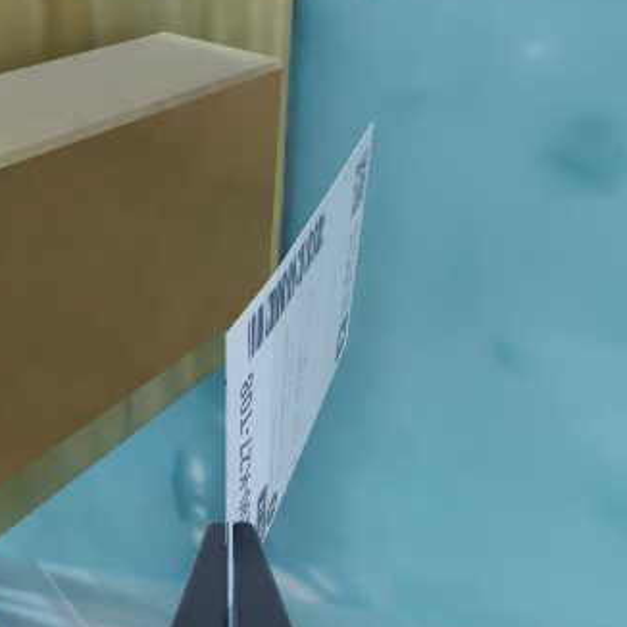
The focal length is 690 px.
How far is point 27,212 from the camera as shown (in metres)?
0.146

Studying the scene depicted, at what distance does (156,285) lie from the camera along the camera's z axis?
194 mm

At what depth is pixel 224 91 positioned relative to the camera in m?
0.188

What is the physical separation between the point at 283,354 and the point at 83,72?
105 mm

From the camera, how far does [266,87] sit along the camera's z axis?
0.668 ft

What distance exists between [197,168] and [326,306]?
0.054 metres

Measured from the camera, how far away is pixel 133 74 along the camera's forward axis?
0.188 m

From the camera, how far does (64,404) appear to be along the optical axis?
179 mm

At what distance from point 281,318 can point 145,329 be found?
77mm

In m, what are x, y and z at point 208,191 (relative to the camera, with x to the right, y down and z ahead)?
(-0.031, -0.035, 0.199)

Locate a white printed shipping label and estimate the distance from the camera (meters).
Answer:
(291, 376), 0.155 meters

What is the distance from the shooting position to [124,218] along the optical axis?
0.173m

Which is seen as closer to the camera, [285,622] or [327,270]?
[285,622]

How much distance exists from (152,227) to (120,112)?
1.30 inches

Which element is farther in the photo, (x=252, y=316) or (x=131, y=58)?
(x=131, y=58)

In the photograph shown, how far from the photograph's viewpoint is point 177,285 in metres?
0.203

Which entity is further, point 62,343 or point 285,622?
point 62,343

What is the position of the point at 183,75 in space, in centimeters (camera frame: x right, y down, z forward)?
(-3.6, -6.5, 18.9)
